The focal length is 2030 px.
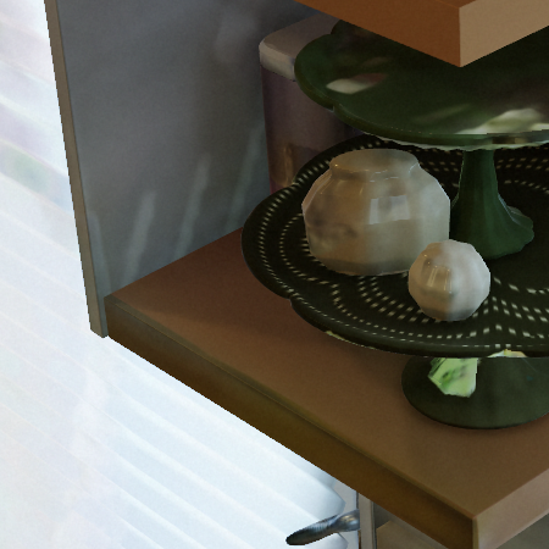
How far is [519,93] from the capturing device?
1.246 metres

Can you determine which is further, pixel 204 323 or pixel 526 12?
pixel 204 323

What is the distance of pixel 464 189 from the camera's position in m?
1.316

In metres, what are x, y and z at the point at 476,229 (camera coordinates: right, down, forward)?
(0.131, -0.029, 1.316)

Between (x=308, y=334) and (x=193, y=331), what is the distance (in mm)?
85

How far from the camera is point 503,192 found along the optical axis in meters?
1.390

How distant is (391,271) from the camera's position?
51.21 inches

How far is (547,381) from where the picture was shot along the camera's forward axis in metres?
1.382

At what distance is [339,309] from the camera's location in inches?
50.01

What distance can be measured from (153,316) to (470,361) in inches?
10.27

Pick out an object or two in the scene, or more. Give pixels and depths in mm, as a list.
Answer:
- small off-white ball (458, 287): 1231 mm
- cream jar (382, 229): 1276 mm

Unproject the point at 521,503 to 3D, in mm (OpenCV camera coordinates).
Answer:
(159, 147, 1310)

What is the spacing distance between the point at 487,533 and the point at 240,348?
25.7cm

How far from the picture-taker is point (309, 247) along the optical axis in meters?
1.342

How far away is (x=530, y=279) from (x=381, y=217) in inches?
4.11

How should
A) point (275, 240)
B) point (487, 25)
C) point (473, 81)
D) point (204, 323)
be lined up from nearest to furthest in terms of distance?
point (487, 25) → point (473, 81) → point (275, 240) → point (204, 323)

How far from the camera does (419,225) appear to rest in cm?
127.8

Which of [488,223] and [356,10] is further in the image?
[488,223]
